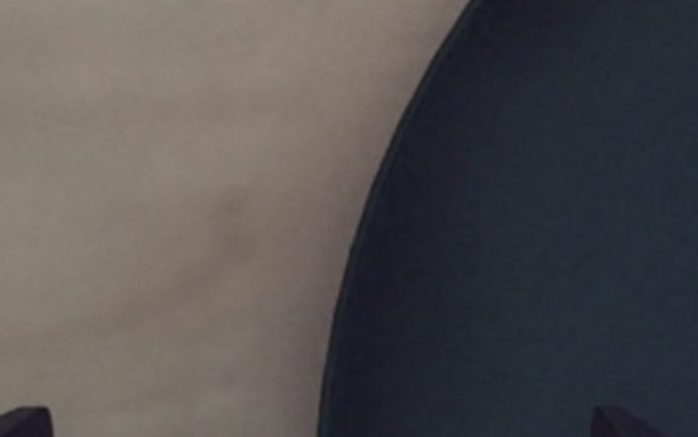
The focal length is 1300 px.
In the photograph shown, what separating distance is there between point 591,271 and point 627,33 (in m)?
0.027

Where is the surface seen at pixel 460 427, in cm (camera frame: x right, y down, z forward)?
(1.3, 2.3, 14.5)

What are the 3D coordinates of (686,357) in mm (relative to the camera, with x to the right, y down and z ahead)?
(37, 15, 143)

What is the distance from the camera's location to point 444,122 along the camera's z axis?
5.62 inches

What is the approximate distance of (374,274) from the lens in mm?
145

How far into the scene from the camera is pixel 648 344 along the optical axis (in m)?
0.143

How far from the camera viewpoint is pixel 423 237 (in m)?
0.144

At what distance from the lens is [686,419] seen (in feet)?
0.471

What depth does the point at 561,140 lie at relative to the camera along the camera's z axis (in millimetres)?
142

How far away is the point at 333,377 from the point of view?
11.7cm

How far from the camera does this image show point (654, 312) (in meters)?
0.143

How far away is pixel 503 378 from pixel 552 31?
3.9 cm

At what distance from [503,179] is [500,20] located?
0.018 m

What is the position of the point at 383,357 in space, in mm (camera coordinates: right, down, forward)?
(4, 15, 145)

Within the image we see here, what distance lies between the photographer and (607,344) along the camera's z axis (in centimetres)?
14.4
